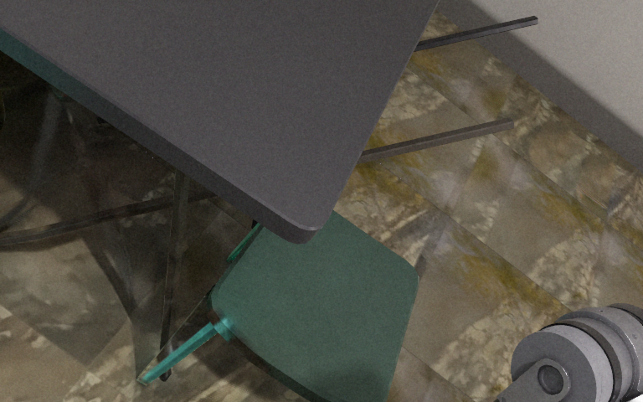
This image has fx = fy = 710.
The distance separating the point at (x=244, y=289) and the green chair seen at (x=310, y=330) is roughly 0.15 metres.
The distance separating the point at (x=293, y=244) and the point at (x=562, y=341) is roughly 0.87 metres.
The distance separating the point at (x=561, y=328) and the point at (x=326, y=399) is roughly 0.71 metres.
The distance separating the point at (x=348, y=289) and the point at (x=199, y=310) is roughly 0.33 metres.
Between the point at (x=561, y=328) and the green chair seen at (x=310, y=330), the one closer to the camera is the point at (x=561, y=328).
The point at (x=326, y=399) is at a depth of 1.33 metres.
The camera is separated from the point at (x=562, y=341) by 0.68 metres.
The point at (x=348, y=289) sits 1.51 metres from the camera.
